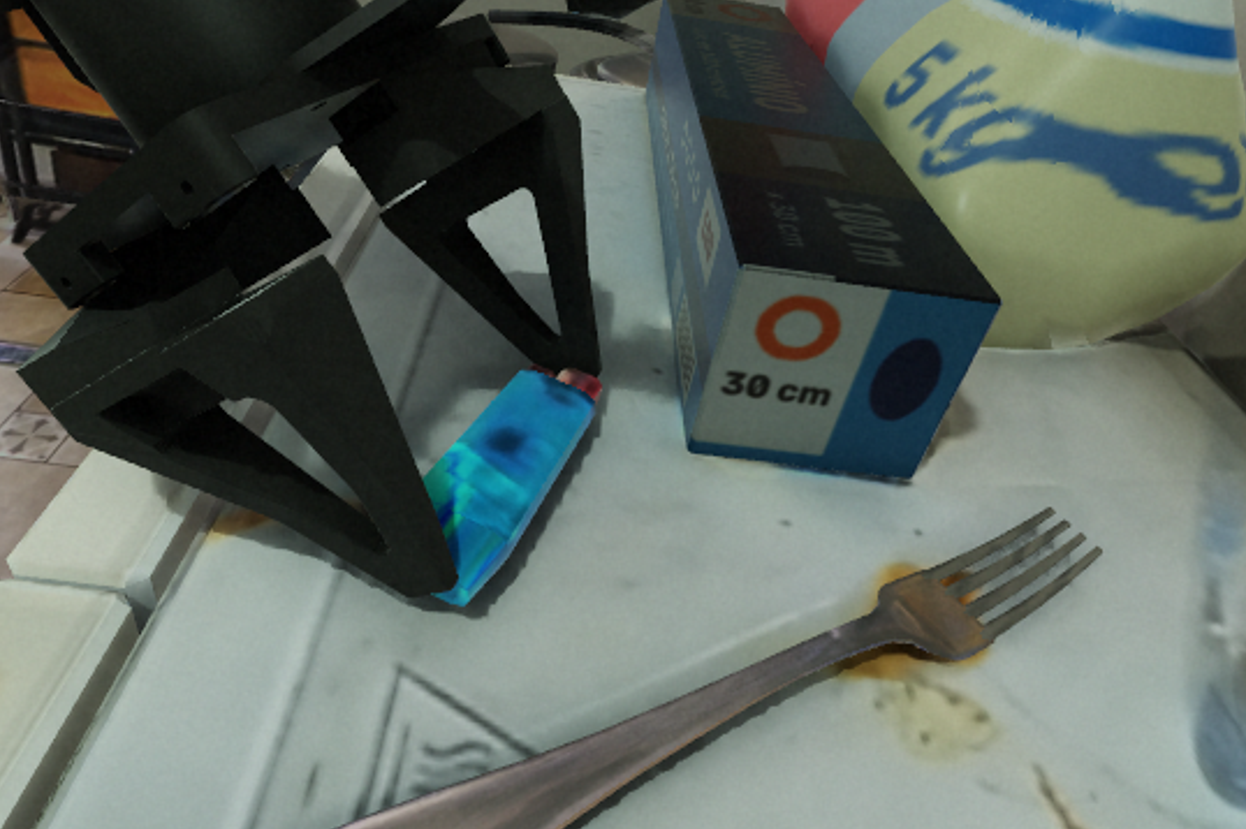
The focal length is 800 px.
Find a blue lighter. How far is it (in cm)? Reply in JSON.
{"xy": [485, 531], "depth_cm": 18.2}
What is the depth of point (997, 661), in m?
0.196
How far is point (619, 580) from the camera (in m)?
0.198
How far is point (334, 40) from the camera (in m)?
0.143
